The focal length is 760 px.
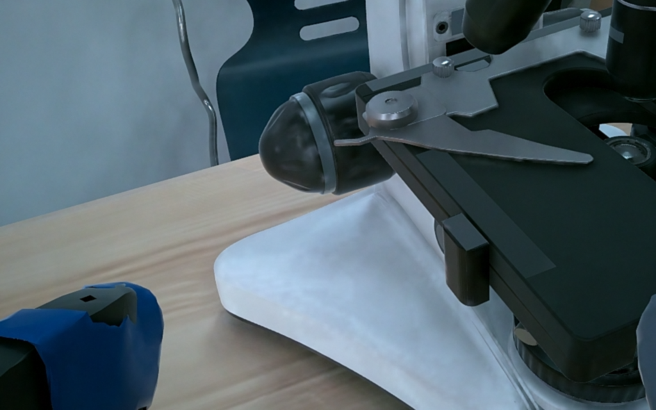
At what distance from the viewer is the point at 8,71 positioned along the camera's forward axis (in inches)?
41.46

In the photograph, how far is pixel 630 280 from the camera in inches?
7.67

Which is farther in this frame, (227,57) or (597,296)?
(227,57)

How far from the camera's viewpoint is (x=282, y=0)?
51.04 inches

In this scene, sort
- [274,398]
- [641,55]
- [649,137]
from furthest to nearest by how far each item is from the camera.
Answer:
[274,398] > [649,137] > [641,55]

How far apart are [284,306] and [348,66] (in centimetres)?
96.2

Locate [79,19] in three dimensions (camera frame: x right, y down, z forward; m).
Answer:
(-0.375, -0.279, 1.140)

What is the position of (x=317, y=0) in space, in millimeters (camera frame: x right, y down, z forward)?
(-24, -466, 1725)

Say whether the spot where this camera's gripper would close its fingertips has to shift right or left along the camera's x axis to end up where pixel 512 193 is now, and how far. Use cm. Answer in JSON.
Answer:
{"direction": "right", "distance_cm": 4.4}

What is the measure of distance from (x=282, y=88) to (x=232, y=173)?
2.429 ft

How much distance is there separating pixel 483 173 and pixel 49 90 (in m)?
1.012

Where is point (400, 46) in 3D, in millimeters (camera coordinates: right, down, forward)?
(31, -68, 326)

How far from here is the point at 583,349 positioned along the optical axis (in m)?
0.184

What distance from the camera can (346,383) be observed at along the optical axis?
40.3 cm

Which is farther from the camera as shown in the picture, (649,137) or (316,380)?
(316,380)

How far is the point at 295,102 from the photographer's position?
0.348m

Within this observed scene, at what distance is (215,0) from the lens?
4.623 ft

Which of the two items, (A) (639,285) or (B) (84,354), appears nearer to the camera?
(B) (84,354)

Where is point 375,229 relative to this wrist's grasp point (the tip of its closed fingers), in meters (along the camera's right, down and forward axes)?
(0.014, 0.000, 0.275)

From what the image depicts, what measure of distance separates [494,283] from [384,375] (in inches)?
6.56

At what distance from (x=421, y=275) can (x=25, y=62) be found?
88.3 cm

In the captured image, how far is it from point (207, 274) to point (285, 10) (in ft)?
2.996

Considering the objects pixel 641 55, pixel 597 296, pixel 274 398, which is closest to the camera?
pixel 597 296

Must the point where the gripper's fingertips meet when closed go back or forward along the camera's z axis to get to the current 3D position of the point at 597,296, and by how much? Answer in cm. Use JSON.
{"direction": "forward", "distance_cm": 6.6}

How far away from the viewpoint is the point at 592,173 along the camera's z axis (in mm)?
230

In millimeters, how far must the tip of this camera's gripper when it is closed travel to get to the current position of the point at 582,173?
126

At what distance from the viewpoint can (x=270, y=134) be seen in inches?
13.61
